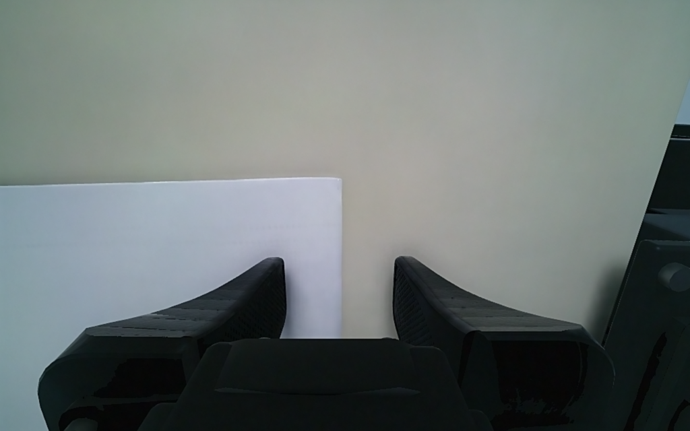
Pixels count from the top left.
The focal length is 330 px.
Q: Not the pixel distance, the real one: how far is the spot at pixel (145, 221) from the spot at pixel (148, 318)? Use a full sentence.
A: The spot at pixel (145, 221) and the spot at pixel (148, 318) sit about 7.2 cm from each other.
Q: How far back from the lens is the spot at pixel (147, 31)? Use a full sentence.
A: The spot at pixel (147, 31) has a depth from the camera of 10.6 cm.
Q: For the spot at pixel (181, 62) and the spot at pixel (148, 318), which is farther from the camera? Use a full sentence.
A: In terms of distance to the camera, between the spot at pixel (181, 62) and the spot at pixel (148, 318) the larger belongs to the spot at pixel (181, 62).
Q: Let me know the depth of the spot at pixel (145, 221). Use a full sentence.
A: The spot at pixel (145, 221) appears at a camera distance of 12.3 cm.
Q: Let me know the depth of the spot at pixel (603, 203). Use a full sentence.
A: The z-distance from the camera to the spot at pixel (603, 203) is 12.6 cm.
